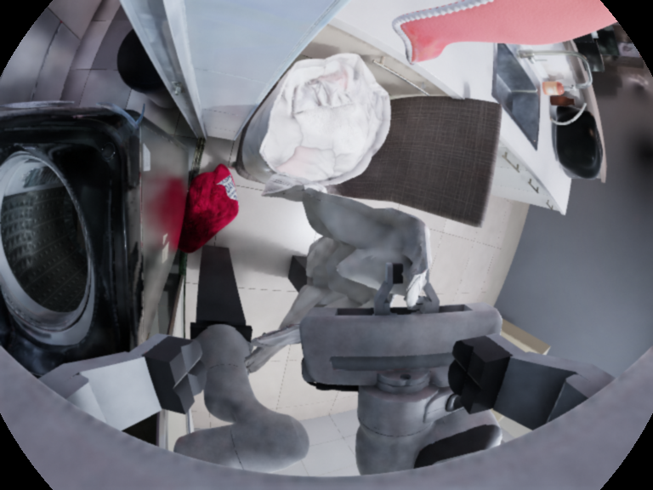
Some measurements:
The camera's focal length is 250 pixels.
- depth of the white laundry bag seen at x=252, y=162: 66.7 centimeters
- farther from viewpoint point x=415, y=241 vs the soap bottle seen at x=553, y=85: the soap bottle seen at x=553, y=85
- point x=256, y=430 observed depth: 33.4 centimeters
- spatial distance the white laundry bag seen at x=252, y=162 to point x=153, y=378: 69.2 centimeters
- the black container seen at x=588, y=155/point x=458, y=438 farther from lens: the black container seen at x=588, y=155
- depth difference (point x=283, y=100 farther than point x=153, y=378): 43.9 centimeters
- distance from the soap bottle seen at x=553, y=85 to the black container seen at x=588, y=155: 41.0 centimeters
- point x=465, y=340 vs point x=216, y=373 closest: point x=465, y=340
